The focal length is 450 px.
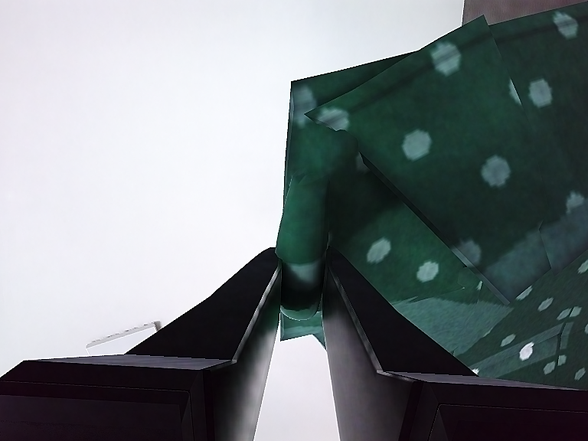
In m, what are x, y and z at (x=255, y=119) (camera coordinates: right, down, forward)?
(-0.045, -0.118, 0.526)

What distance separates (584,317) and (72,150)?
0.466m

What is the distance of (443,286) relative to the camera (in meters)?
0.171

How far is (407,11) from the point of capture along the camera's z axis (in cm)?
53.0

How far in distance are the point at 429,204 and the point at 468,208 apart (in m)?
0.012

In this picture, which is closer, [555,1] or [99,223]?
[555,1]

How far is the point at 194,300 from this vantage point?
24.42 inches

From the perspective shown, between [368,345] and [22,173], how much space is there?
0.487 metres

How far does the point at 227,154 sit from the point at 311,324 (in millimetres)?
402

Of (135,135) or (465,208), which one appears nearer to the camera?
(465,208)

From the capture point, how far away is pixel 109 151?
48.3 cm

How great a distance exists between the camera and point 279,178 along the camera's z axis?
22.66 inches

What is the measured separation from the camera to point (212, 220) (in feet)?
1.871

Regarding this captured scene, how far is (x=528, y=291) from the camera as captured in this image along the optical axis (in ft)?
0.667

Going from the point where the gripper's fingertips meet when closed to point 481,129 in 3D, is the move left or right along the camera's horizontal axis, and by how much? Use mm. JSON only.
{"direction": "right", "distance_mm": 51}

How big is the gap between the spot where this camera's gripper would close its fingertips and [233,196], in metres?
0.445

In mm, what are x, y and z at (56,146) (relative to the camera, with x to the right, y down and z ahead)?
(-244, -76, 462)

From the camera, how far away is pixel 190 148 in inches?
20.24

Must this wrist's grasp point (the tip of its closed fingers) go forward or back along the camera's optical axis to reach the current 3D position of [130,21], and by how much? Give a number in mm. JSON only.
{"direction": "forward", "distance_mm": 304}

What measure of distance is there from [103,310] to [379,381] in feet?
1.883

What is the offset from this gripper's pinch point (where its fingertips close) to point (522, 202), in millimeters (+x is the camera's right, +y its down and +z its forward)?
(64, -17, 4)

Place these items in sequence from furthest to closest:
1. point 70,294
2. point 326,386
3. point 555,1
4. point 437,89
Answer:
point 326,386
point 70,294
point 555,1
point 437,89

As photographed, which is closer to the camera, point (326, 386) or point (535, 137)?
point (535, 137)

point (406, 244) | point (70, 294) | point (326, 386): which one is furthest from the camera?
point (326, 386)

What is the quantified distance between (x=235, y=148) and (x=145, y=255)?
17.4 centimetres

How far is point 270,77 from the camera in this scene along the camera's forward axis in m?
0.508

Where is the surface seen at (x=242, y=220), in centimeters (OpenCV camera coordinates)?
(-6.7, 0.1, 58.6)
